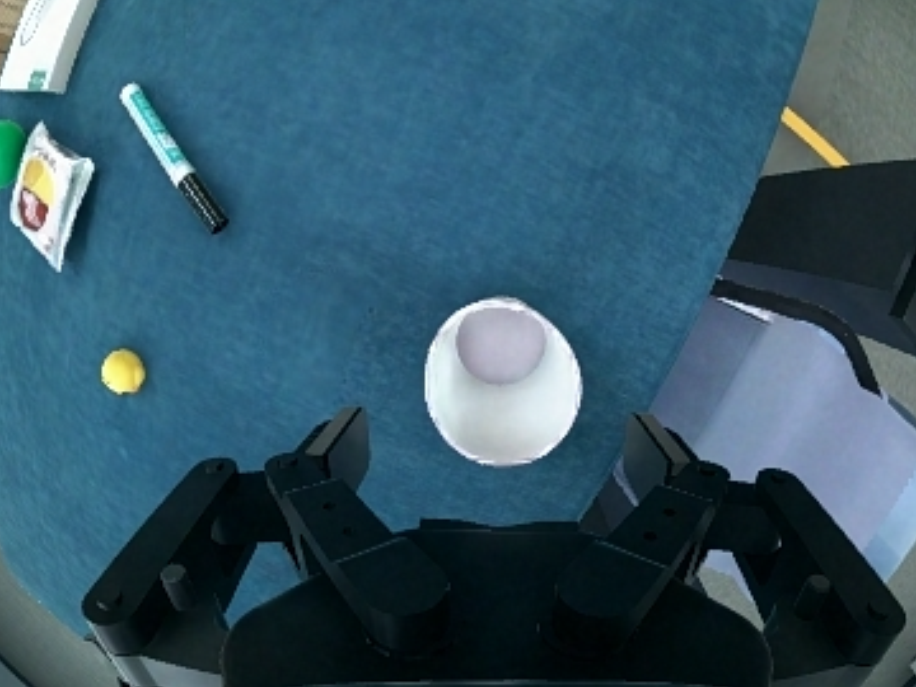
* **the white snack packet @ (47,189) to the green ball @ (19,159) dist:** 7 centimeters
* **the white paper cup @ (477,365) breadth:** 7 centimeters
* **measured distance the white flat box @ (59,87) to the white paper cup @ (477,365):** 42 centimeters
